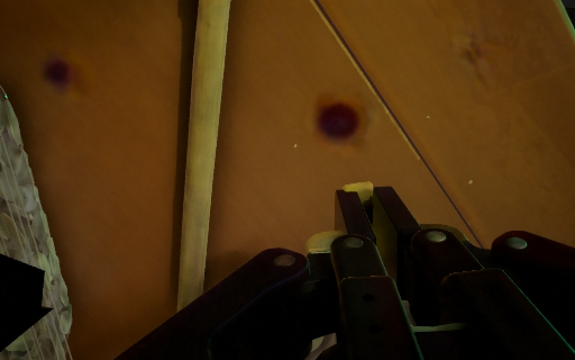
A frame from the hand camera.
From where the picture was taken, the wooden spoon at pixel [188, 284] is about 236 millimetres away.
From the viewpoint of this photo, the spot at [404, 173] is 235 millimetres away.
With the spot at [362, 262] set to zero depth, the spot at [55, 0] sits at 82 millimetres.
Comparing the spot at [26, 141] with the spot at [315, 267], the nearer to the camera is the spot at [315, 267].
